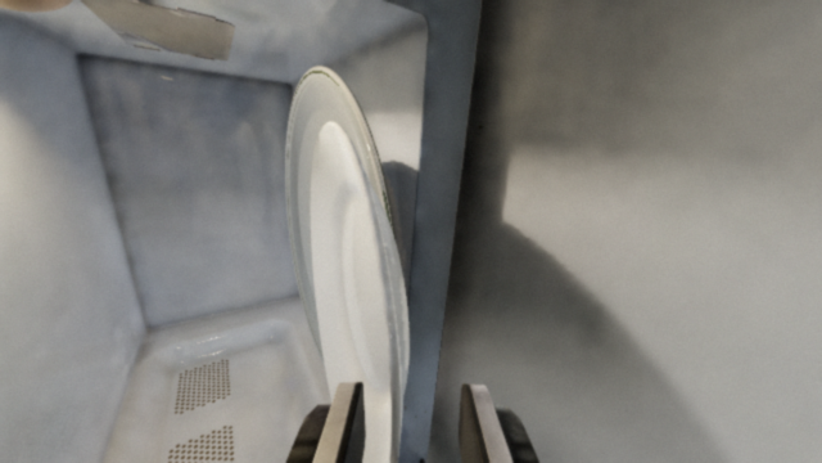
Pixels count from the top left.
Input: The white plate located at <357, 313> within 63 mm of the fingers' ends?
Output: No
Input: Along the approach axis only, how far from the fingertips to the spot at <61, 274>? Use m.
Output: 0.102 m
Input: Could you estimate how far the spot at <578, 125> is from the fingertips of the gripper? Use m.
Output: 0.120 m
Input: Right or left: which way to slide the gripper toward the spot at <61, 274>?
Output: Left
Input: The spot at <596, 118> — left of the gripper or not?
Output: No
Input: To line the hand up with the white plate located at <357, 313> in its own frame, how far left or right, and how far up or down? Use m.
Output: 0.035 m to the left, 0.023 m down
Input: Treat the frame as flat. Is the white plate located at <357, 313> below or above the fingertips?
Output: Above
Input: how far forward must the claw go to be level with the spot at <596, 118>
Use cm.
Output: 4.6 cm
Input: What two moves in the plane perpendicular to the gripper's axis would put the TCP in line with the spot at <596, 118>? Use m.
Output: 0.071 m to the right, 0.087 m up
